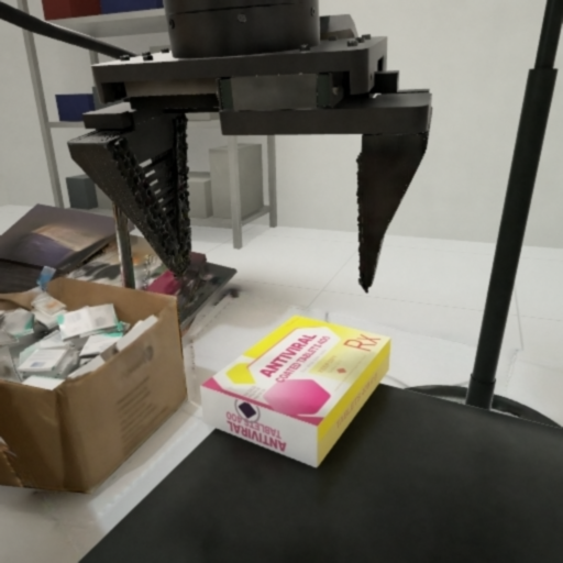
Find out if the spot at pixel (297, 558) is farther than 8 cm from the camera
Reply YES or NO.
YES.
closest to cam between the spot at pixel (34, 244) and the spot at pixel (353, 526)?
The spot at pixel (353, 526).
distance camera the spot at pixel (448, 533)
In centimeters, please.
~19.9 cm.
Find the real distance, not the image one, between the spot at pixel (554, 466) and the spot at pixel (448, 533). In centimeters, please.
~7.4 cm.
